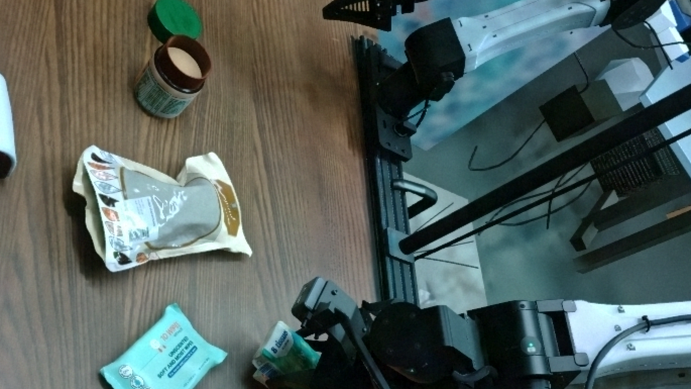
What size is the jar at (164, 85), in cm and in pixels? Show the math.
Real size ≈ 9.9 cm
Edges: (144, 108), (201, 45)
Apparent size = √((201 − 144)² + (108 − 45)²) = 85 px
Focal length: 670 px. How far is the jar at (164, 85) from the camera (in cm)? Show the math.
Distance from the camera = focal length × real size / apparent size = 670 × 9.9 / 85 = 78.0 cm
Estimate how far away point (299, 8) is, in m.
1.065
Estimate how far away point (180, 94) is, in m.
0.765
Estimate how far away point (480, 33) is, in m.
0.913
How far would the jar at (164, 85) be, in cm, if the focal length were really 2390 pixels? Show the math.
Distance from the camera = focal length × real size / apparent size = 2390 × 9.9 / 85 = 278.4 cm
